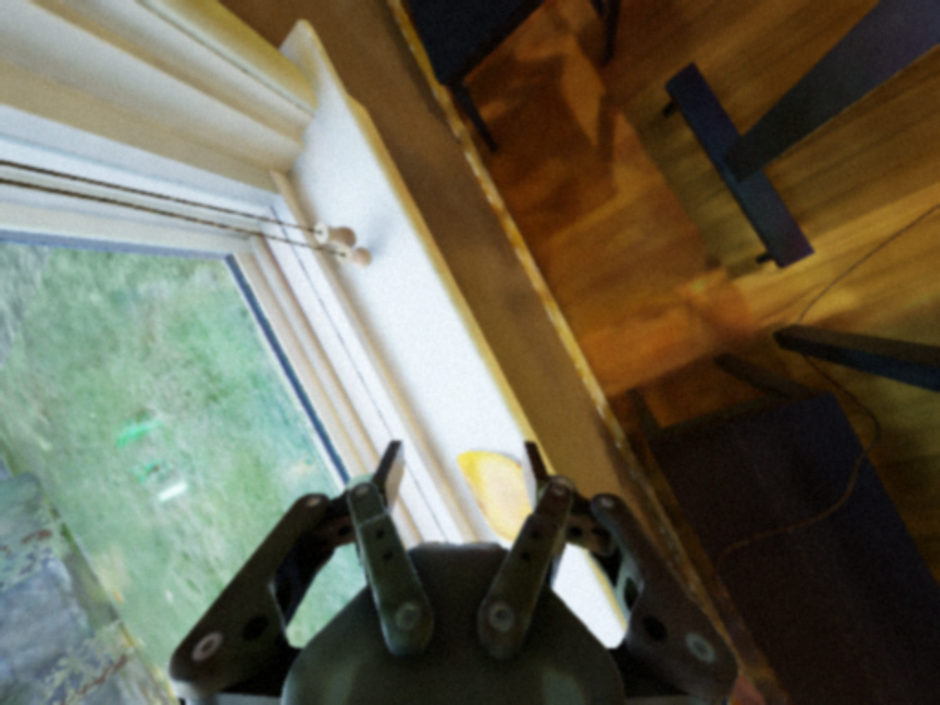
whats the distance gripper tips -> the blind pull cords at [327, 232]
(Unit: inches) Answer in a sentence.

The blind pull cords lie roughly 7.5 inches from the fingertips.

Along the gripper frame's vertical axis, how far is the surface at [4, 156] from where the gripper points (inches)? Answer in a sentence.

In the gripper frame, the vertical correction needed to align with the surface at [4, 156] is 6.4 inches up.

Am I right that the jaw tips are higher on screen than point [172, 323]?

No.

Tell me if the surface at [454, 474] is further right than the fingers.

no

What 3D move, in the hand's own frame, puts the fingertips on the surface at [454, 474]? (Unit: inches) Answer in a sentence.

In the end effector's own frame, reaching the surface at [454, 474] takes a move of 0.4 inches left, 3.4 inches down and 3.3 inches forward.

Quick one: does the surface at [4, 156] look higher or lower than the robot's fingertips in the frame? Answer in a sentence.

The surface at [4, 156] is higher in the frame.

